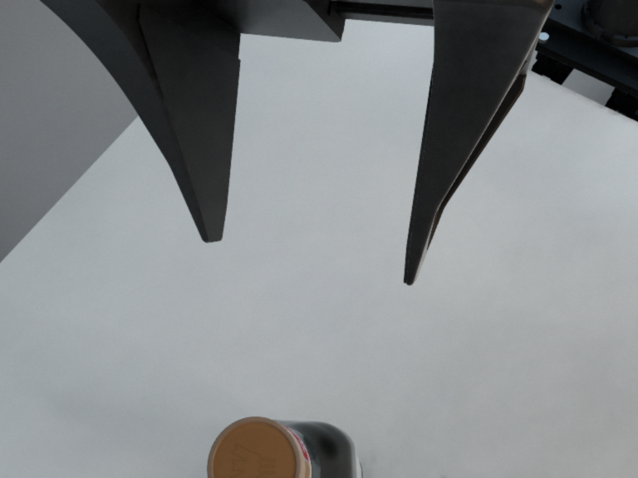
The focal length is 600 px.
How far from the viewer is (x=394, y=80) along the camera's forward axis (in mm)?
562

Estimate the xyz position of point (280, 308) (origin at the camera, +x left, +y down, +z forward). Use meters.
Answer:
(0.031, 0.055, 0.480)

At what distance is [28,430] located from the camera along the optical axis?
456mm

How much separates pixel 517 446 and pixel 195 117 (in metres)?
0.342

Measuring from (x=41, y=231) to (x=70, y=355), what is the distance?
0.123 m

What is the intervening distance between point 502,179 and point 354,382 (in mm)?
210

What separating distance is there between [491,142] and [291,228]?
0.616 feet

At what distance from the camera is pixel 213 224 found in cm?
22.3

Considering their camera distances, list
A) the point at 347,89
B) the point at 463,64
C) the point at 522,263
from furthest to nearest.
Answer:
the point at 347,89
the point at 522,263
the point at 463,64

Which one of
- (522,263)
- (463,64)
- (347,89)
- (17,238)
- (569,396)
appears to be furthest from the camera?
(17,238)

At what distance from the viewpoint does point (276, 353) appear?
0.465 meters

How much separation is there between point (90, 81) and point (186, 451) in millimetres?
1374

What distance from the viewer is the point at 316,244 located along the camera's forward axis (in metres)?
0.500

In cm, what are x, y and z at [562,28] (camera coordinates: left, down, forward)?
(-21.2, -18.4, 53.6)

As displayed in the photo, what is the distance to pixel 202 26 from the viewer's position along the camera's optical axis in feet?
0.645

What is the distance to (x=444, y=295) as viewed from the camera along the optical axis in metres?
0.473

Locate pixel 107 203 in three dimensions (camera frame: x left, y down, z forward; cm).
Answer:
(19.1, -3.2, 53.5)

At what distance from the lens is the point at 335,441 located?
257 millimetres

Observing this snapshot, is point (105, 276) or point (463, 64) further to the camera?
point (105, 276)

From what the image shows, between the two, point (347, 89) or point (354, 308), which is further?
point (347, 89)

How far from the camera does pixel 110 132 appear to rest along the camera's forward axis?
150.1 cm

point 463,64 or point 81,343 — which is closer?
point 463,64

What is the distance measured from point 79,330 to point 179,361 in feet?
0.300
